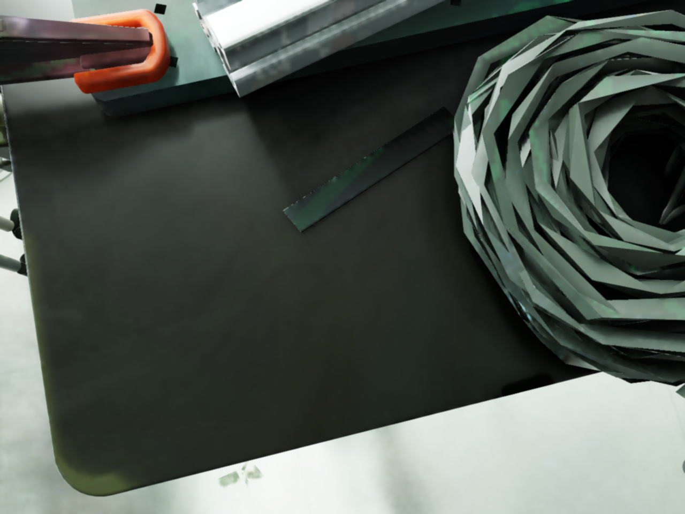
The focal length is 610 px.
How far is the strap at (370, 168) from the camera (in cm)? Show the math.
True span ≈ 1.2 cm
Opposite edges: (364, 158), (379, 181)
Apparent span = √((379 - 364)² + (181 - 158)²) = 27 px
Distance from the camera = focal length · true span / apparent span = 610 · 1.2 / 27 = 27.1 cm
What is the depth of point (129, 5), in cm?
26.5
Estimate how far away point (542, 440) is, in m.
0.967
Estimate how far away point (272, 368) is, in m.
0.250
